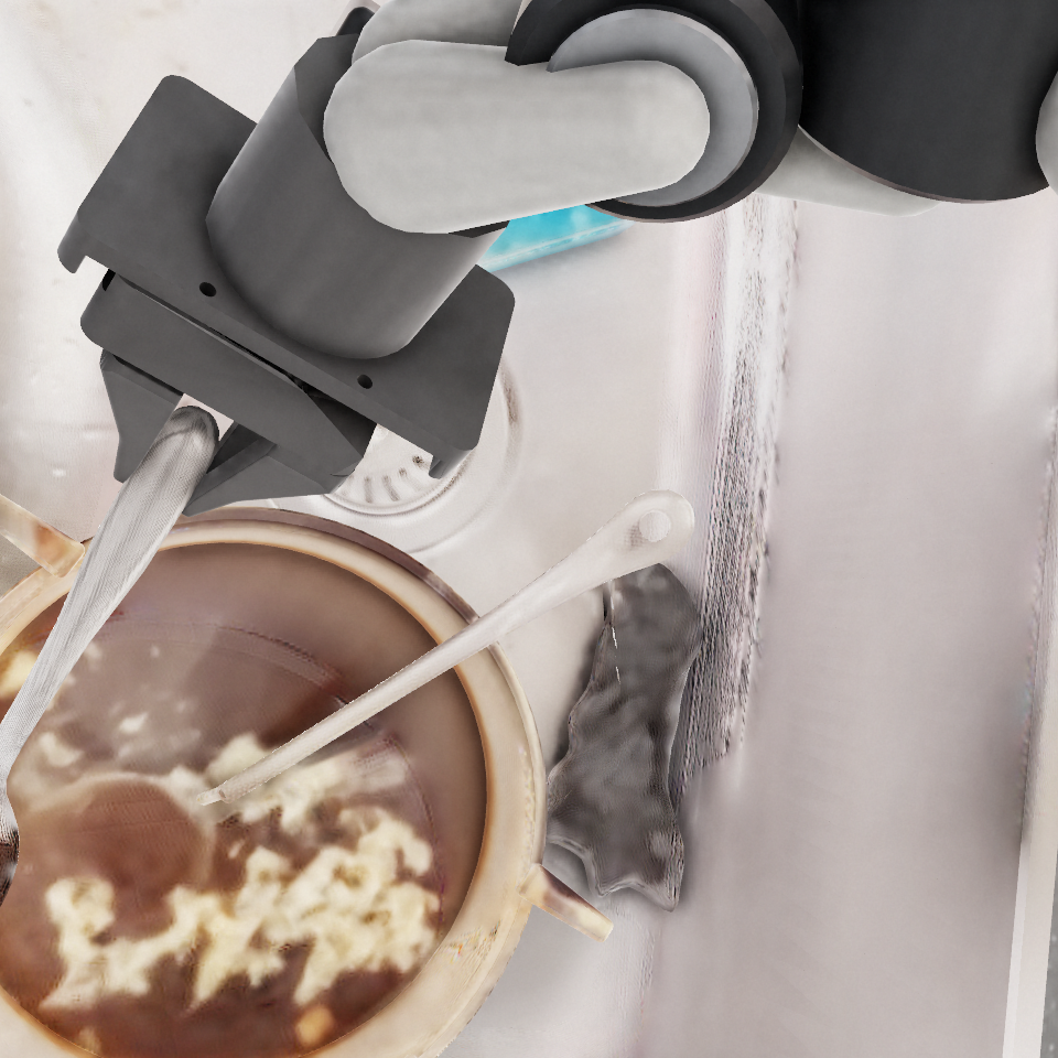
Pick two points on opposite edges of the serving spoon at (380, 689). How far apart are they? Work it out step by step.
Real size: about 21.3 cm
Opposite edges: (196, 801), (690, 504)
Size in the image = sqrt((690 - 196)^2 + (801 - 504)^2) = 576 px
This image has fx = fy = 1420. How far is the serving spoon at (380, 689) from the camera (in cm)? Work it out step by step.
Depth = focal length * real size / size in the image = 1420 * 21.3 / 576 = 52.5 cm
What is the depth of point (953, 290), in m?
0.51
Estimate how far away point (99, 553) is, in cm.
39.6
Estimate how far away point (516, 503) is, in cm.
61.7
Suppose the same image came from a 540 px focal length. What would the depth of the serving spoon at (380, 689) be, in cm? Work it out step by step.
Depth = focal length * real size / size in the image = 540 * 21.3 / 576 = 20.0 cm
